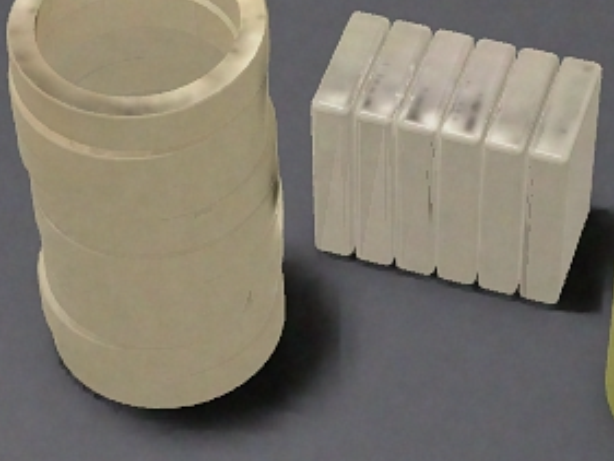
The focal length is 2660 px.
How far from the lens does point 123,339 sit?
3.316 feet

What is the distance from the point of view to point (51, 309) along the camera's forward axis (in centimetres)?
102.8

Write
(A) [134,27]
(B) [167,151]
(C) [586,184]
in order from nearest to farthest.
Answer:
(B) [167,151] → (A) [134,27] → (C) [586,184]

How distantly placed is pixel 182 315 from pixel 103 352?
0.040m

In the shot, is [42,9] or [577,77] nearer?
[42,9]

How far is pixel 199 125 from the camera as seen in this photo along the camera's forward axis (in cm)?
92.9

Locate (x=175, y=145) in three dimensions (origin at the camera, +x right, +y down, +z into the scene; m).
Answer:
(-0.046, -0.030, 0.931)

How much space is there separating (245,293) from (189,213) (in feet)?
0.205

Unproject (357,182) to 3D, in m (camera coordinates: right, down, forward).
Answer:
(0.020, -0.019, 1.050)

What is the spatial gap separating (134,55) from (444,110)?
121 mm

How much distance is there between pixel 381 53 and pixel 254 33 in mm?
111

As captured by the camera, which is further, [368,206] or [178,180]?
[368,206]

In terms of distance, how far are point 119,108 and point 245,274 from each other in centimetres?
10.7

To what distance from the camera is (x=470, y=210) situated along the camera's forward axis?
3.414 ft

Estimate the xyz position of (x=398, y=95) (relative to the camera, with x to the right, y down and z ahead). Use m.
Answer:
(0.035, -0.052, 1.027)

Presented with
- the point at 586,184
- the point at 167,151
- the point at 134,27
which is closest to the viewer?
the point at 167,151

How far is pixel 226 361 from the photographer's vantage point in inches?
40.59

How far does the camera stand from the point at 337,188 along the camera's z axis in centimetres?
105.6

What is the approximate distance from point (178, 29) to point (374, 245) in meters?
0.137

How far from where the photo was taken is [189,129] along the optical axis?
3.044 ft

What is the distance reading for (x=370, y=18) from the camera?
105.4cm

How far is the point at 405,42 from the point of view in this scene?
1045 mm
